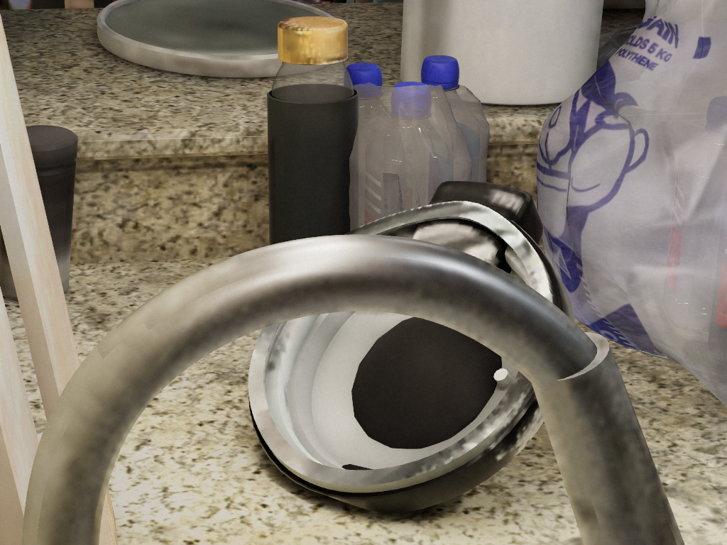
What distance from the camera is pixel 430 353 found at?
1158mm

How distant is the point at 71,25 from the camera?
70.60 inches

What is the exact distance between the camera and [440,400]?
3.722ft

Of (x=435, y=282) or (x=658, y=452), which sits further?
(x=658, y=452)

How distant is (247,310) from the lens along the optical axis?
1.691 ft

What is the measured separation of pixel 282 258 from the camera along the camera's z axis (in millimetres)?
519

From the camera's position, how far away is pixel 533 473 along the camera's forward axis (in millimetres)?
1143

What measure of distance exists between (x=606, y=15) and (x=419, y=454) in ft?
2.918

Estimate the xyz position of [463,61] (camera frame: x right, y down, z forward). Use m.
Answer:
(0.087, -0.185, 1.529)

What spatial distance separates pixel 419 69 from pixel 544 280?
49.9 cm

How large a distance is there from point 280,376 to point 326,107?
24.6 cm

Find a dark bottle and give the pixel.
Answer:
[304, 151]

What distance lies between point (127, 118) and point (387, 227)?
0.376 metres

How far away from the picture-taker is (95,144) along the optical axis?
1435mm

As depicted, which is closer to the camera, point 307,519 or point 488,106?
point 307,519

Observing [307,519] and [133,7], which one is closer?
[307,519]

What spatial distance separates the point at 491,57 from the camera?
4.987 feet

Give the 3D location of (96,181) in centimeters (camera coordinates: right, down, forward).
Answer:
(-22.3, -7.6, 146.0)
